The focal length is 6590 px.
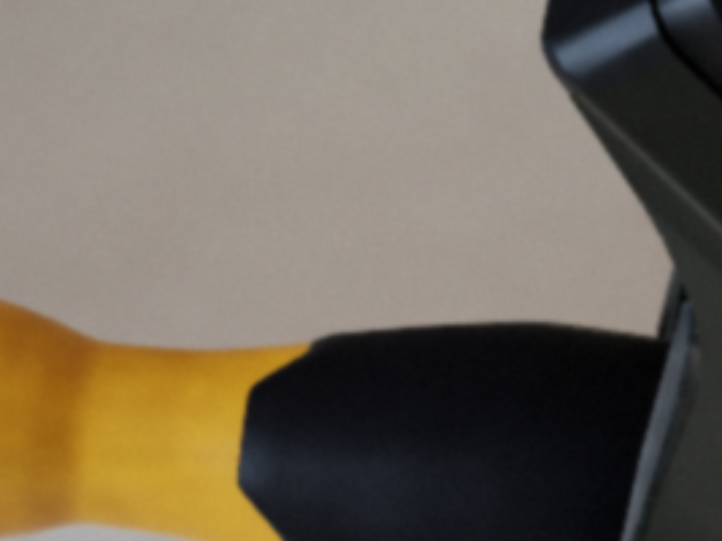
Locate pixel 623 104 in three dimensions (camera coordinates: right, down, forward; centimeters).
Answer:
(2.1, -1.3, 53.5)

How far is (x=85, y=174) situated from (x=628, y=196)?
118mm

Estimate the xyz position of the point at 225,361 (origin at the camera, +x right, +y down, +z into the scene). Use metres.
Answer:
(-0.013, 0.009, 0.643)

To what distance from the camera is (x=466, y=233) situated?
142.2cm

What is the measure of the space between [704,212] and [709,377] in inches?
1.30

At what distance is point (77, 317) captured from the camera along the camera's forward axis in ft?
4.587

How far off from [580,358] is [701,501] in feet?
0.124

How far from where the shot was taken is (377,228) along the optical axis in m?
1.421

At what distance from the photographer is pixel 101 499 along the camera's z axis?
25.24 inches

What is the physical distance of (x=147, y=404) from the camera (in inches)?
25.16

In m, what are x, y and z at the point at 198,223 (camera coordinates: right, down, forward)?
(-0.035, -0.010, 1.420)

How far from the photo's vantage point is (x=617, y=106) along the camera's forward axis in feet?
1.755

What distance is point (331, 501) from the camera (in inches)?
24.95

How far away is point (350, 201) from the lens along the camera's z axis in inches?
56.17

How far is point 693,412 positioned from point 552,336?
0.185 feet

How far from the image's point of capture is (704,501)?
0.600 metres
